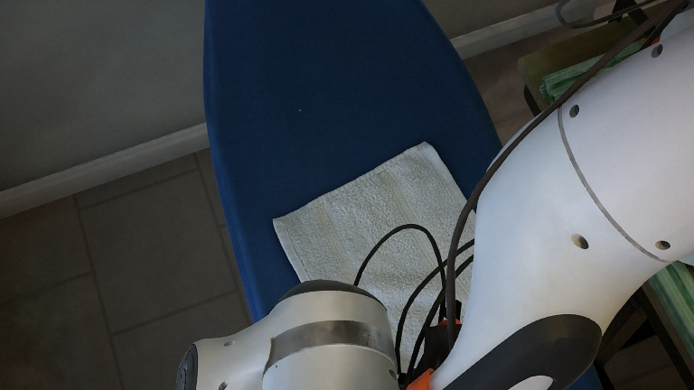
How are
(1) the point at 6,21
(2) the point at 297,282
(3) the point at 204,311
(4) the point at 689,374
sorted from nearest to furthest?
(2) the point at 297,282 → (4) the point at 689,374 → (1) the point at 6,21 → (3) the point at 204,311

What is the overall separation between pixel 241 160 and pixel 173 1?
2.130ft

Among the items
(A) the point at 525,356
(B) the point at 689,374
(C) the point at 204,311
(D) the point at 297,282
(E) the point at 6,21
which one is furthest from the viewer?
(C) the point at 204,311

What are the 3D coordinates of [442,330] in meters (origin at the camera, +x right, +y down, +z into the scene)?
(0.076, 0.108, 0.717)

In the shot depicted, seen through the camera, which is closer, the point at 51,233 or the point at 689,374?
the point at 689,374

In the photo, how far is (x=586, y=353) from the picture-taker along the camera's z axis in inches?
19.53

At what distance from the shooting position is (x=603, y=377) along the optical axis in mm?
1724

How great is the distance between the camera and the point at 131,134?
79.06 inches

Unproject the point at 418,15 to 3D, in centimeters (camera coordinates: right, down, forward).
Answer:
(9.5, -23.7, 119.5)

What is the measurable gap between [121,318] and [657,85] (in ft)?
5.633

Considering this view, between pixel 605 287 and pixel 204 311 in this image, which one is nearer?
pixel 605 287

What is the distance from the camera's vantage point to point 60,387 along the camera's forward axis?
195.1 cm

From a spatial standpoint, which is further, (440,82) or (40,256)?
(40,256)

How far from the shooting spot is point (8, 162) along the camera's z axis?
193.8 centimetres

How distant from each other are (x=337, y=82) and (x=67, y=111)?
0.890 m

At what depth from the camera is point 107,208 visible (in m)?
2.108

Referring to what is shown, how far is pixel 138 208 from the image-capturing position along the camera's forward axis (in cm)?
210.3

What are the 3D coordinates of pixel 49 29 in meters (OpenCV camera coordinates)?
(-0.529, -0.295, 1.607)

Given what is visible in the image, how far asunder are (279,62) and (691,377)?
0.657 m

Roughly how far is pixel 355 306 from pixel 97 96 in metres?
1.335

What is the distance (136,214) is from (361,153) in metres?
1.107

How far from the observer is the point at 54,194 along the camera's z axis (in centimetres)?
210.1

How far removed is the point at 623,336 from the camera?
143.3 centimetres
